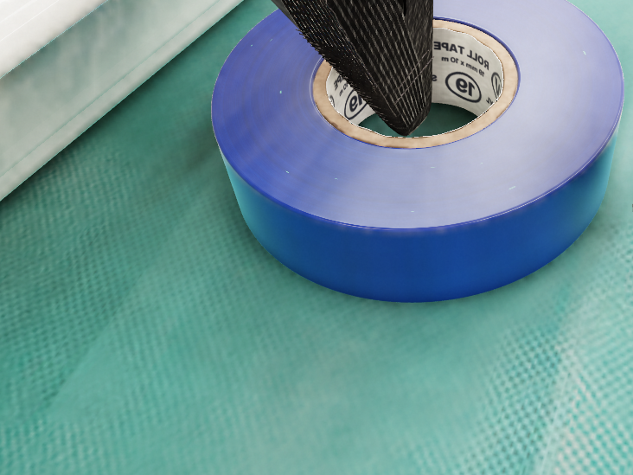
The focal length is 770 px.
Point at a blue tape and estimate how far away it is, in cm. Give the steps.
Position in the image: (272, 126)
Edge pixels: (233, 190), (624, 86)
Apparent size = √((624 - 233)² + (190 - 86)²) = 405 px
Physical size ≈ 7.0 cm
Depth = focal length · physical size / apparent size = 770 · 7.0 / 405 = 13.3 cm
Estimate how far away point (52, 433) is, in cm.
12.2
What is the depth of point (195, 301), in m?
0.136
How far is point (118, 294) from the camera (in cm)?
13.9
